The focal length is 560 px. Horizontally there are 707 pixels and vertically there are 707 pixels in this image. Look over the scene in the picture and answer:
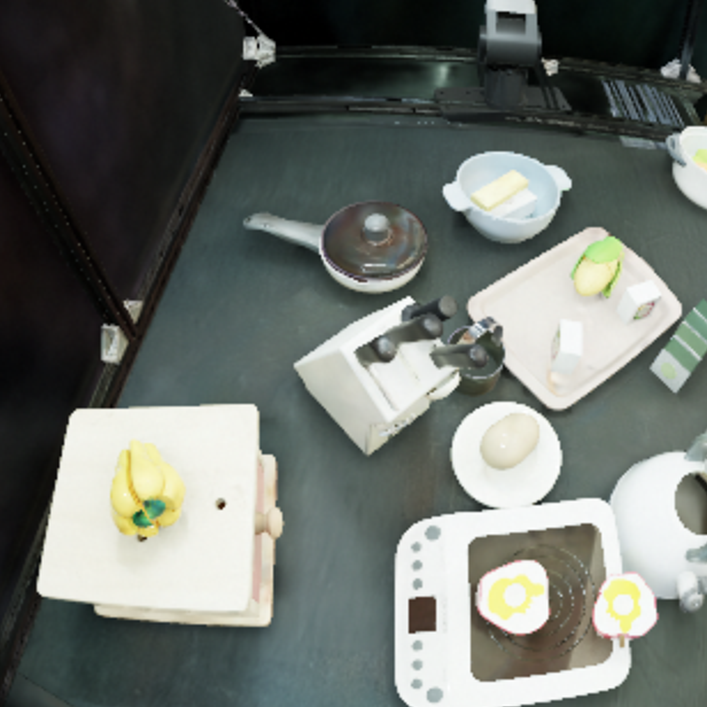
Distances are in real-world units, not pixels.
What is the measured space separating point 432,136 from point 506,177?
0.161 metres

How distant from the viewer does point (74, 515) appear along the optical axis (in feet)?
1.160

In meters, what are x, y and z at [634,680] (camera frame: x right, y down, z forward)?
(0.246, 0.264, 0.378)

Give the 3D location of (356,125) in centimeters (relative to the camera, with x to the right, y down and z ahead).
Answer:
(1.5, -32.0, 75.8)

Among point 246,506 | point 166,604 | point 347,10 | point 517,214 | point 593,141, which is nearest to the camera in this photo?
point 166,604

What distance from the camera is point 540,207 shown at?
0.633 m

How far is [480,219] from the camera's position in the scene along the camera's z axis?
1.932 feet

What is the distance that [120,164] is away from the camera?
0.513 metres

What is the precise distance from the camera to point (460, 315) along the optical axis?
1.882ft

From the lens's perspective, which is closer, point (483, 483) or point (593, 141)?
point (483, 483)

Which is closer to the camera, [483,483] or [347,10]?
[483,483]

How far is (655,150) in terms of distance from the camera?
713 millimetres

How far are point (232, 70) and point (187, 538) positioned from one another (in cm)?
73.9

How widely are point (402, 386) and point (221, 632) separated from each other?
24.2cm

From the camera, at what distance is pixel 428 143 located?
72.7cm

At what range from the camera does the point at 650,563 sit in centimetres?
38.9

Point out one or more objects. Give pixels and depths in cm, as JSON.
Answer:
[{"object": "dark brown pot lid", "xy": [363, 255], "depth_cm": 56.4}, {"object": "white round pot", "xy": [698, 184], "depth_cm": 62.3}, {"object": "white kettle", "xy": [664, 531], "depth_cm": 38.4}, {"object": "blue grey pot", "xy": [510, 232], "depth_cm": 58.6}, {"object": "apple", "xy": [499, 597], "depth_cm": 36.9}]

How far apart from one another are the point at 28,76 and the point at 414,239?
1.301ft
